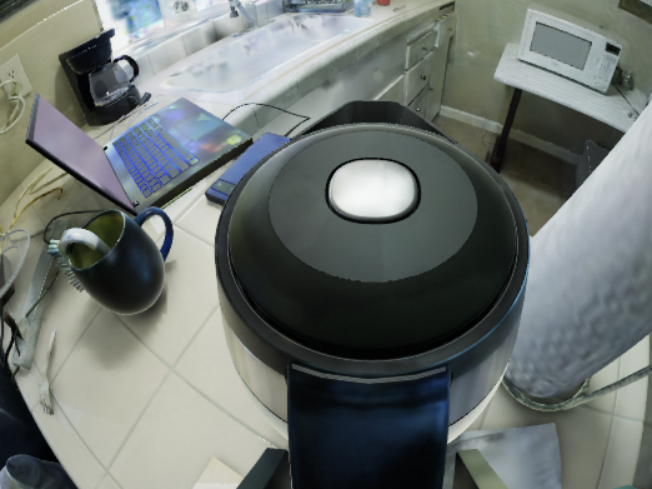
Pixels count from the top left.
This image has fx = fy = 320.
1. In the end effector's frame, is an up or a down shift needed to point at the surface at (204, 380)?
In the gripper frame, pointing straight at the surface at (204, 380) requires the gripper to move down.
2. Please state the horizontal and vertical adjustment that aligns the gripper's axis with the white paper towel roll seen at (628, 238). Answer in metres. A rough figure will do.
Go 0.14 metres to the right and 0.08 metres up.
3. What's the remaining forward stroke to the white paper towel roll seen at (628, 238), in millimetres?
30 millimetres in the pointing direction.
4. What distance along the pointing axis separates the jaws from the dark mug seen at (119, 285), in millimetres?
The dark mug seen at (119, 285): 163 millimetres.
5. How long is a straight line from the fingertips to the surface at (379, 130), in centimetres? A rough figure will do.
Close to 12 centimetres.
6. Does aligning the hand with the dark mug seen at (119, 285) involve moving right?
Nope.
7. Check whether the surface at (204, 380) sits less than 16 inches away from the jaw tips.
Yep.
